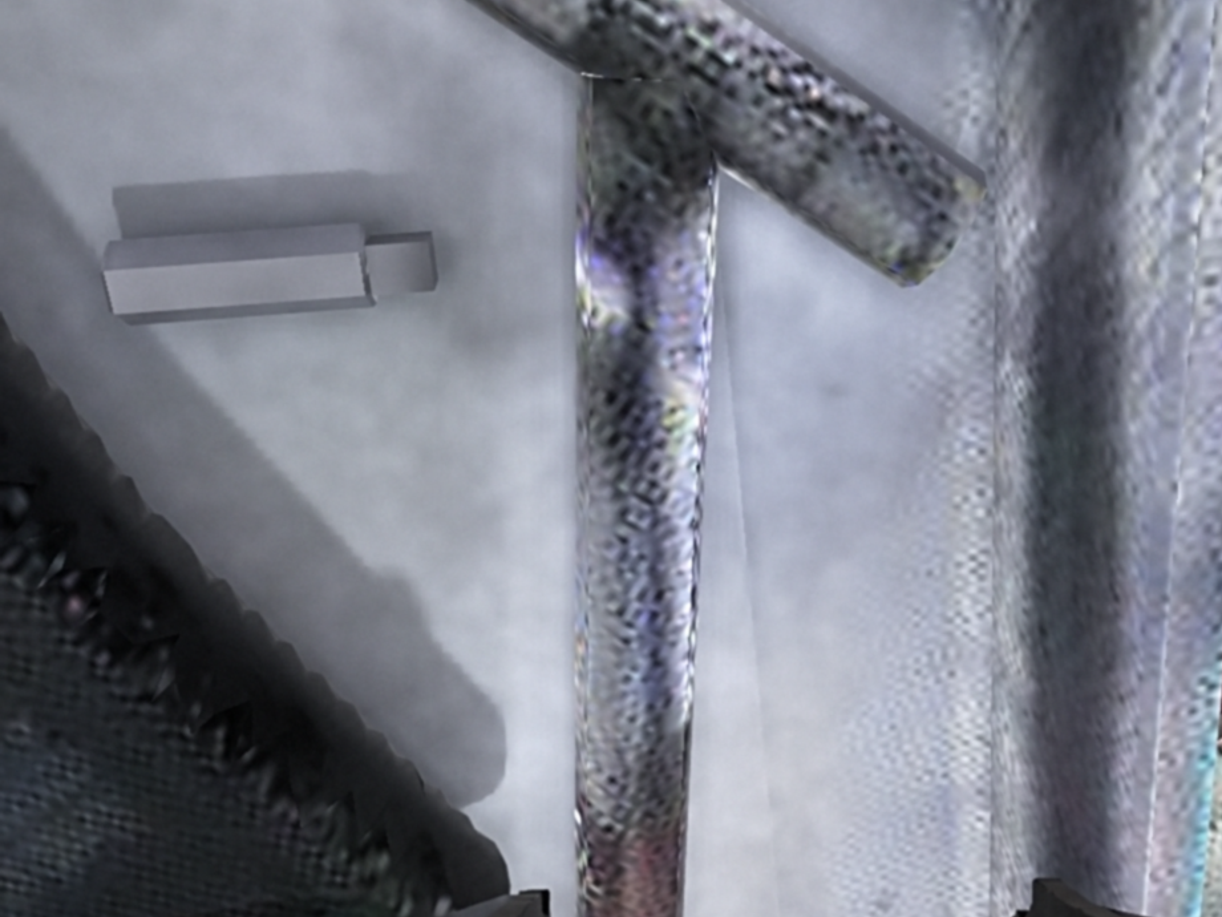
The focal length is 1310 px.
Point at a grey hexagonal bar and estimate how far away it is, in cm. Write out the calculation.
Pixel: (308, 262)
Opposite edges: (102, 284), (435, 260)
Size in the image = sqrt((435 - 102)^2 + (284 - 260)^2) = 334 px
Physical size ≈ 4.1 cm
Distance = focal length * physical size / size in the image = 1310 * 4.1 / 334 = 16.1 cm
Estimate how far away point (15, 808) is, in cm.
16.4
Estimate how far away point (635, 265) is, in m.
0.163
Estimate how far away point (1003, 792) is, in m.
0.218
